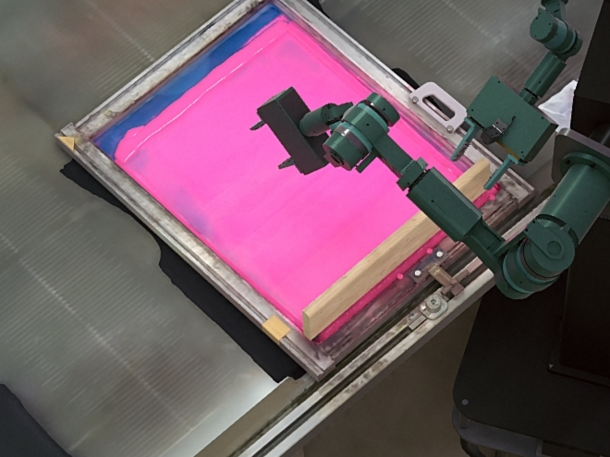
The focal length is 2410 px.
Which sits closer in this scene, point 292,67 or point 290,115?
point 290,115

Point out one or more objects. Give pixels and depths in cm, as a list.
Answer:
- wooden squeegee (331, 306): 441.6 cm
- black shirt panel (259, 353): 448.0 cm

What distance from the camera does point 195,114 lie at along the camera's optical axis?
187.25 inches

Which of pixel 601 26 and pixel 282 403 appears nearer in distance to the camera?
pixel 601 26

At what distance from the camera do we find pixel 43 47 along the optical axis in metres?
4.86

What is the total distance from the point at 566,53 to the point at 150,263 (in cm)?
88.1

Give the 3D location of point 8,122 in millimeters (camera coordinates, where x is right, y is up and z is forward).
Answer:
(-586, 210, 4770)

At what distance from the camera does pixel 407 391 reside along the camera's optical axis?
529.3cm

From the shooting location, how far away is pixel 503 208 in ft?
15.09

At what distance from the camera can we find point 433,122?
15.412 feet

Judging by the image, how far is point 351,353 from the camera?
4476mm

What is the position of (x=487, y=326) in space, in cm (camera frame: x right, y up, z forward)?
(37.3, -20.0, 493.0)

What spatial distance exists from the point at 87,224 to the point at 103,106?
0.26 m

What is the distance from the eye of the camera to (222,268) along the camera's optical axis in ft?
14.91

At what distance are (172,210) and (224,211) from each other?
0.10 metres

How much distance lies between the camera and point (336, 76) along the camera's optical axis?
15.719ft

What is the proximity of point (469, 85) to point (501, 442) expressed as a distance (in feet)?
2.42

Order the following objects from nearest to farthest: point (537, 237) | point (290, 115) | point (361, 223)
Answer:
1. point (537, 237)
2. point (290, 115)
3. point (361, 223)
